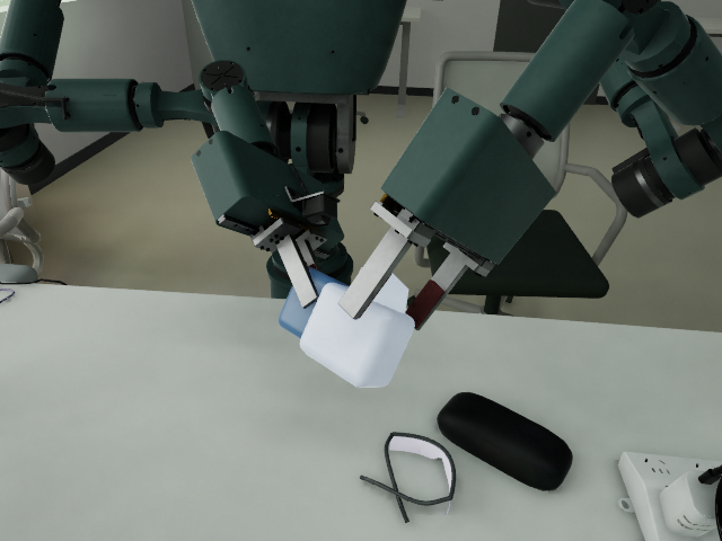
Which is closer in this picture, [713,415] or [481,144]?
[481,144]

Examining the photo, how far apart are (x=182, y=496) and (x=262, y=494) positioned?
72 millimetres

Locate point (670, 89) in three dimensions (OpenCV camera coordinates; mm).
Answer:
(258, -151, 443)

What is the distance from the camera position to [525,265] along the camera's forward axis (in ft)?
4.764

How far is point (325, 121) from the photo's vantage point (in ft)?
2.612

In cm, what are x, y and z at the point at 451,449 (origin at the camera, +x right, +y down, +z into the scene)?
(9.1, 17.9, 53.2)

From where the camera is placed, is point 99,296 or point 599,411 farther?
point 99,296

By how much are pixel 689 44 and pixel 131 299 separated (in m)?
0.698

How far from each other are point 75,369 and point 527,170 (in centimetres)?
54.6

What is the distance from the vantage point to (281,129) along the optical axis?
2.685 ft

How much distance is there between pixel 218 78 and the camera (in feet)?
1.884

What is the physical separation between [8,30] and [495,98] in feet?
4.466

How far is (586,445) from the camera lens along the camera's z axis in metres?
0.540

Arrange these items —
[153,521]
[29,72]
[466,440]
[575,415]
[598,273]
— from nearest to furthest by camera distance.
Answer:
1. [153,521]
2. [466,440]
3. [575,415]
4. [29,72]
5. [598,273]

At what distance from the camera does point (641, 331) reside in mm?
703

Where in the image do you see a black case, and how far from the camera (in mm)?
(511, 436), 504 mm

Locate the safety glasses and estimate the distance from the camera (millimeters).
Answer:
(401, 438), 519 millimeters

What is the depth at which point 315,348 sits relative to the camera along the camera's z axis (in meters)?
0.414

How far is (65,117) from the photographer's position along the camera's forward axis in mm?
582
